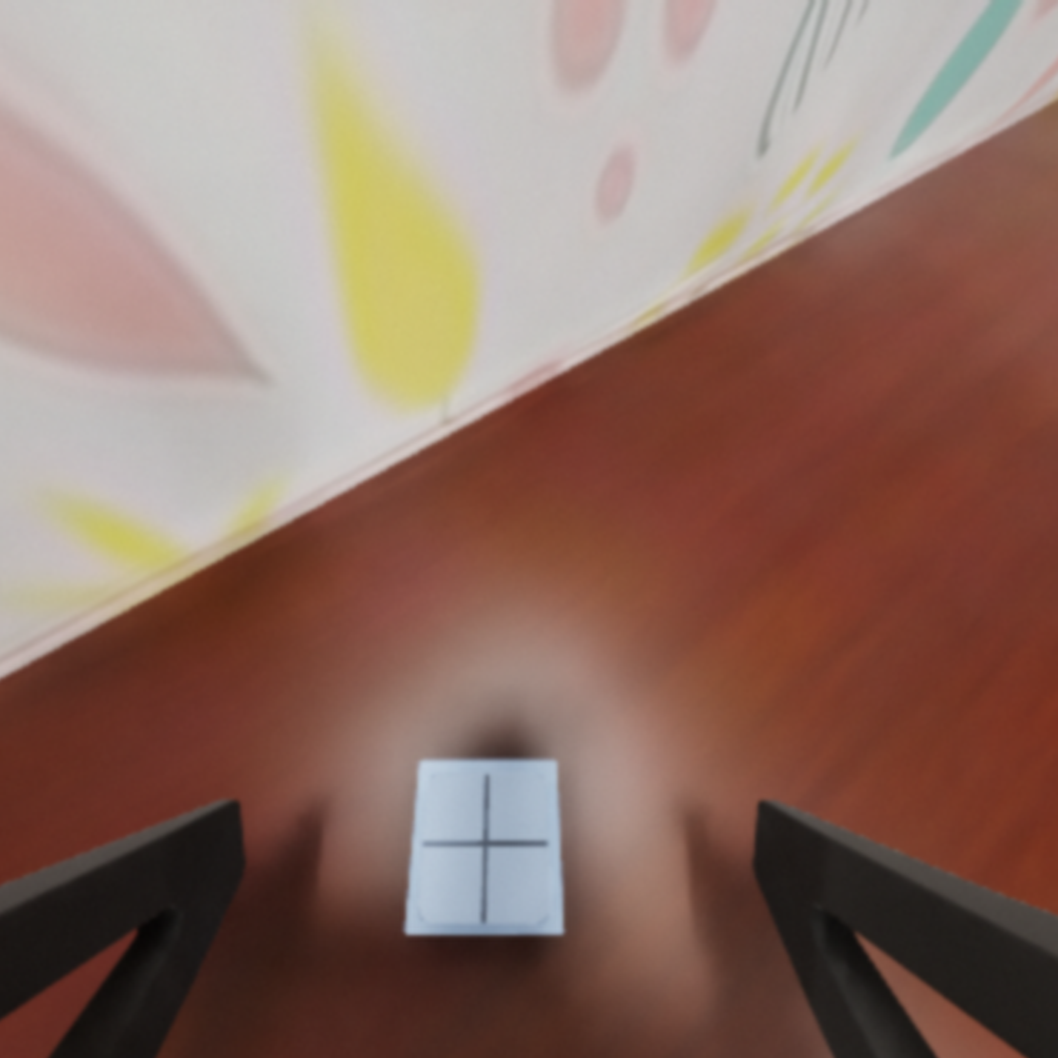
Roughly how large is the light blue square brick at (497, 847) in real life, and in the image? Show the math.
Actual size: about 3.2 cm
Endpoints: (412, 847), (560, 847)
Size in pixels = 560 - 412 = 148 px
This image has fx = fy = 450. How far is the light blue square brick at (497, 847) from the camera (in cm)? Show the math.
Depth = focal length * actual size / size in pixels = 450 * 3.2 / 148 = 9.7 cm
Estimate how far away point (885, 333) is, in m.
0.204
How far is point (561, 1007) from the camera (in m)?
0.098
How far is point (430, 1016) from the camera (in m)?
0.098
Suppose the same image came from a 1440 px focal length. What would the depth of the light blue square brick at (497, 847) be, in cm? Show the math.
Depth = focal length * actual size / size in pixels = 1440 * 3.2 / 148 = 31.1 cm
